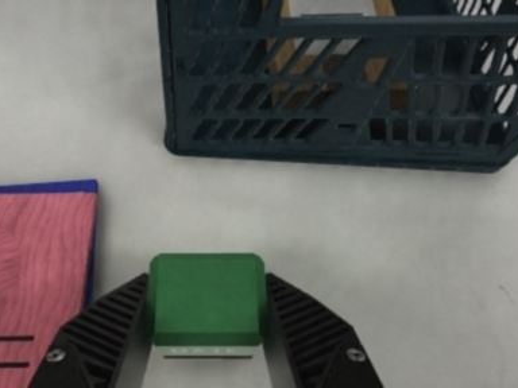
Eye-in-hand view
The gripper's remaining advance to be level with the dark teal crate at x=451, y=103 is 127 millimeters.
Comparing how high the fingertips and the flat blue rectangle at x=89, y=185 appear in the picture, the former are lower.
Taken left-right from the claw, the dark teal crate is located 164 millimeters right.
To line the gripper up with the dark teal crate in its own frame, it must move 70 millimeters up.
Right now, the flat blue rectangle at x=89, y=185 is 111 millimeters from the gripper tips.
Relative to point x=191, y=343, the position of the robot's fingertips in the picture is higher.
